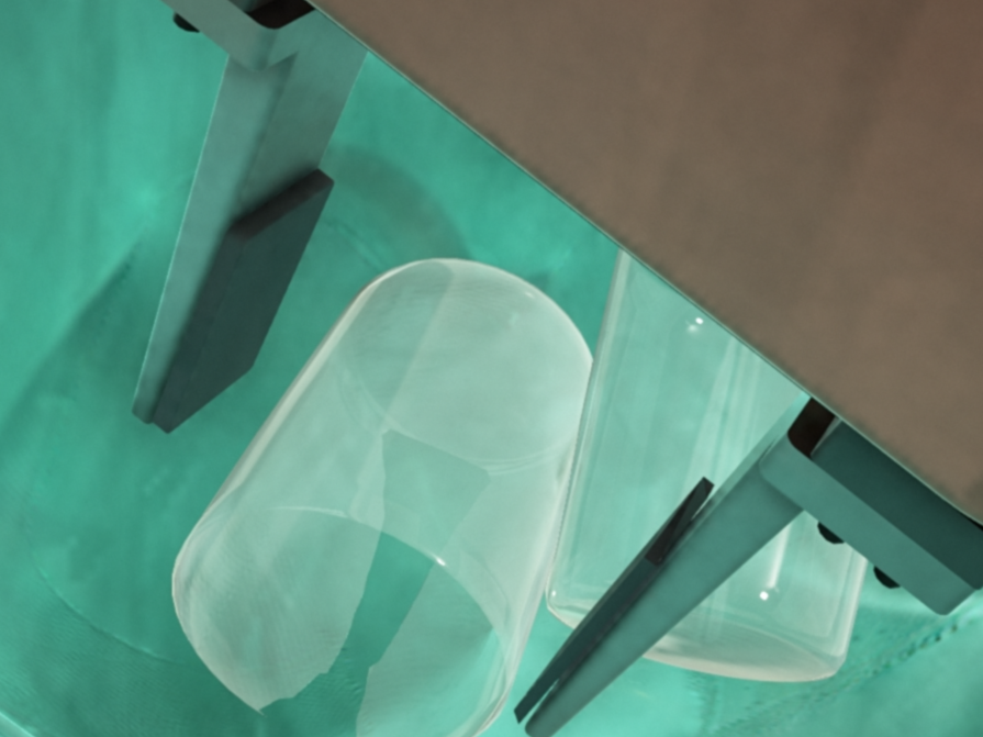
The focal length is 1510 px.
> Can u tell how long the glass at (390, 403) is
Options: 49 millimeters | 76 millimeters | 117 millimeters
76 millimeters
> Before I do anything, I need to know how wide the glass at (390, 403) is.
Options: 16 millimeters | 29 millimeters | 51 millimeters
51 millimeters
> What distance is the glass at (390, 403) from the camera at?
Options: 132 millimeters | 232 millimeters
232 millimeters
